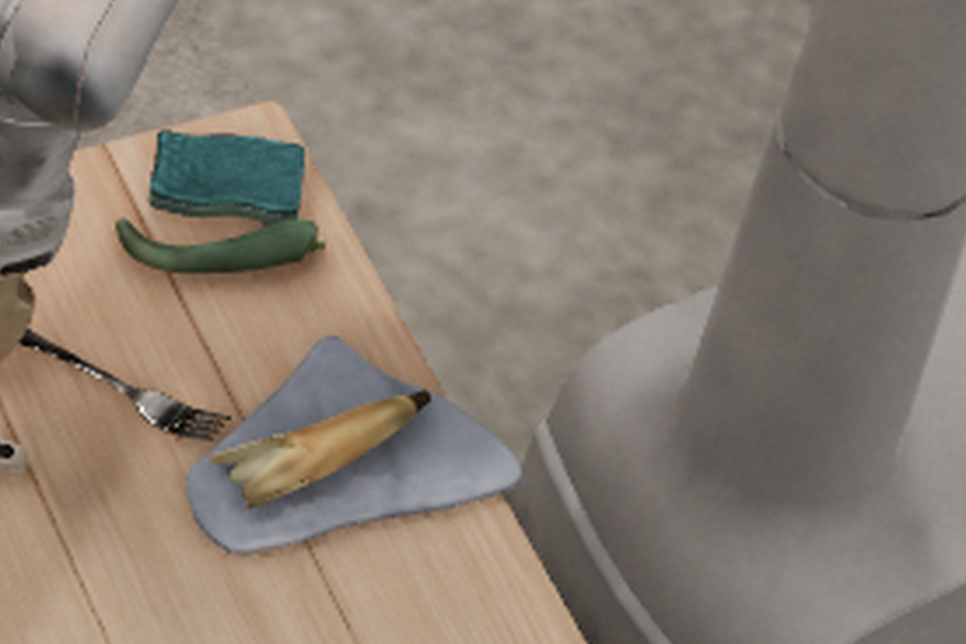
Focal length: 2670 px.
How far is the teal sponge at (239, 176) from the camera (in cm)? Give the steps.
Actual size: about 11.0 cm
Edges: (154, 170), (300, 182)
Size in pixels = sqrt((300 - 154)^2 + (182 - 170)^2) = 146 px
Depth = focal length * actual size / size in pixels = 2670 * 11.0 / 146 = 201.2 cm
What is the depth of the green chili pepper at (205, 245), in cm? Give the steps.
Actual size: about 15.2 cm
Edges: (119, 244), (325, 248)
Size in pixels = sqrt((325 - 119)^2 + (248 - 244)^2) = 206 px
Depth = focal length * actual size / size in pixels = 2670 * 15.2 / 206 = 197.0 cm
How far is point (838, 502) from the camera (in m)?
2.094
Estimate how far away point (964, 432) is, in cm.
222.6
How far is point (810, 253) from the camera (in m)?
1.901
